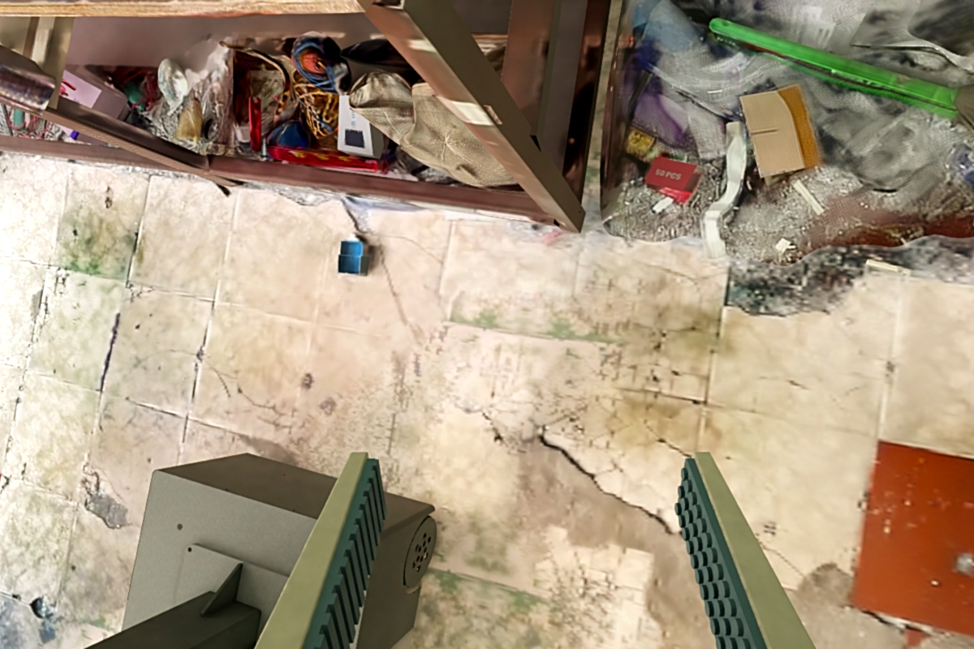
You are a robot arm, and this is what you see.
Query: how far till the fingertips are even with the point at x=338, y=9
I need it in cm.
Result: 40.2 cm.
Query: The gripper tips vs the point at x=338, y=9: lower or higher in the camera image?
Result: The gripper tips are lower in the camera image.
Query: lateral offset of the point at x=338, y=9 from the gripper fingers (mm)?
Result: That's 147 mm to the left.
